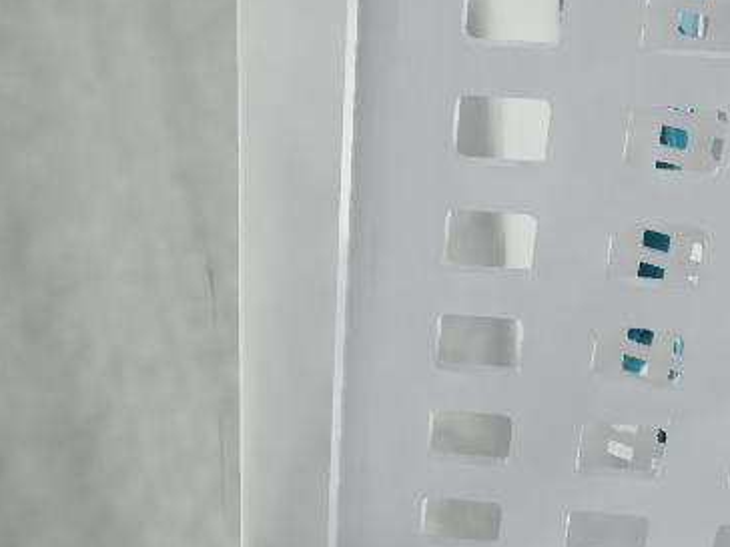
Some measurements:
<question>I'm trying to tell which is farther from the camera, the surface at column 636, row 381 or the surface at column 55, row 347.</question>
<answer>The surface at column 55, row 347.</answer>
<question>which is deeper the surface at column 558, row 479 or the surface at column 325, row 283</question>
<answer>The surface at column 558, row 479.</answer>
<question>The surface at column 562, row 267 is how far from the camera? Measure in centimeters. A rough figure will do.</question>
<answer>~11 cm.</answer>
